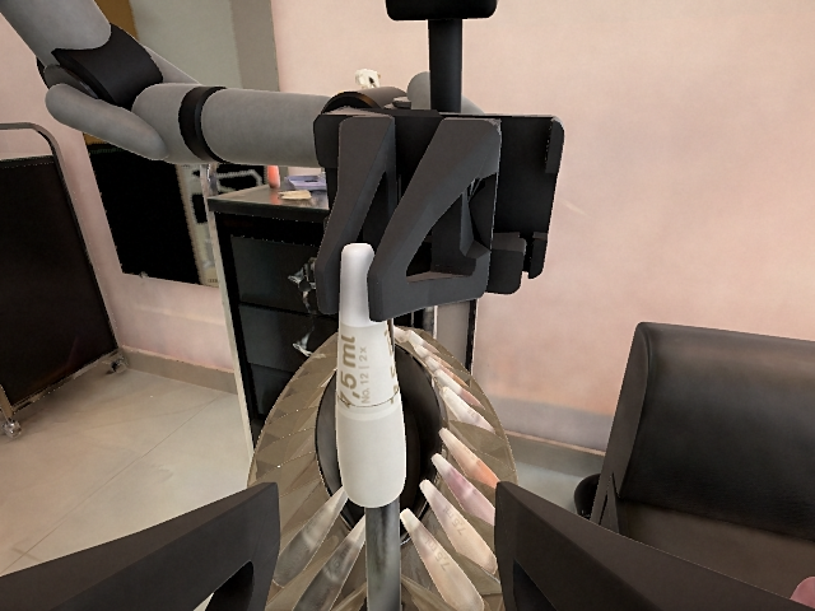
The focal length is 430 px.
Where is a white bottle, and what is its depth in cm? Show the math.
Location: (371, 432)
Opposite edges: (337, 451), (406, 445)
Size in pixels = √((406 − 337)² + (451 − 445)²) = 69 px
Physical size ≈ 2.2 cm
Depth = focal length × physical size ÷ size in pixels = 430 × 2.2 ÷ 69 = 13.7 cm
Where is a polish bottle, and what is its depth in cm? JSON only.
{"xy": [462, 530], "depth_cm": 34.0}
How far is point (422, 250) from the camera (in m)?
0.182
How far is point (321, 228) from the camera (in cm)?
73.9
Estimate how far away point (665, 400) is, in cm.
66.6
